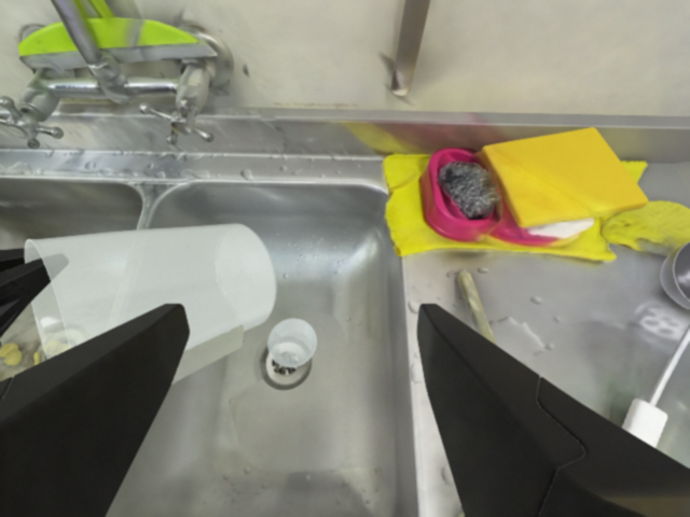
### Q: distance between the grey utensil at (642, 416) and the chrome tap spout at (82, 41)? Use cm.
60.3 centimetres

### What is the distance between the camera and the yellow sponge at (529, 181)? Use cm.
39.1 centimetres

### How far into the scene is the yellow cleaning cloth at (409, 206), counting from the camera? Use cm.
43.2 centimetres

